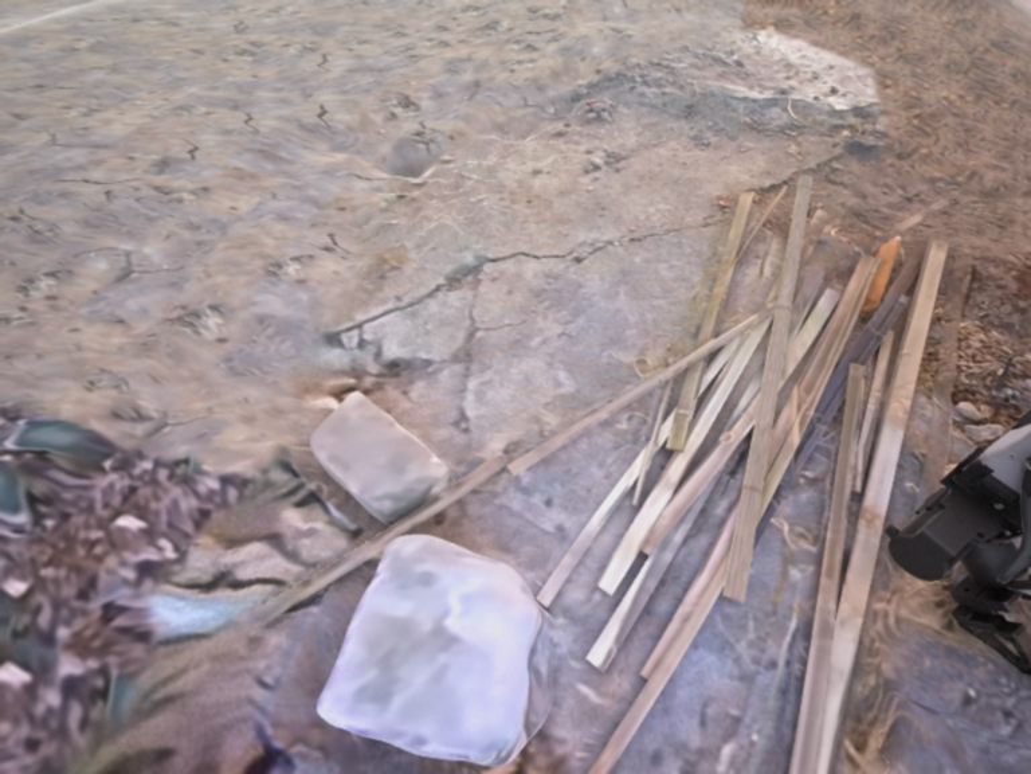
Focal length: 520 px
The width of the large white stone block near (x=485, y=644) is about 267 millimetres.
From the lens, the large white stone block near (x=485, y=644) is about 611 millimetres away.
